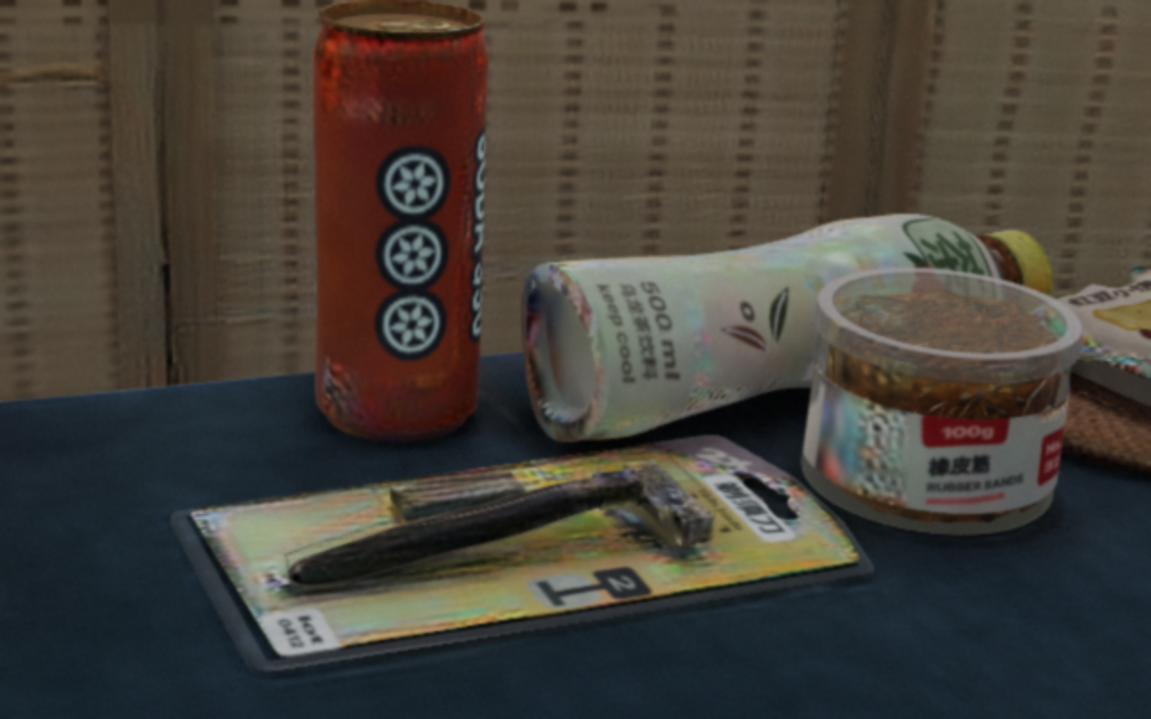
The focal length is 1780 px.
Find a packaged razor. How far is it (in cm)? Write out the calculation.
Location: (669, 507)
Opposite edges: (208, 596), (827, 507)
Span in the image = √((827 - 208)² + (596 - 507)²) = 625 px
True span ≈ 19.9 cm
Distance from the camera = focal length · true span / span in the image = 1780 · 19.9 / 625 = 56.7 cm
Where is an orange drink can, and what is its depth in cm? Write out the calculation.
Location: (394, 213)
Opposite edges: (315, 221), (483, 221)
Span in the image = 483 - 315 = 168 px
True span ≈ 5.7 cm
Distance from the camera = focal length · true span / span in the image = 1780 · 5.7 / 168 = 60.4 cm
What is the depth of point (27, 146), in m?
1.18
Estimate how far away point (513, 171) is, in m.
1.26
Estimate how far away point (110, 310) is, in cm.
123.3
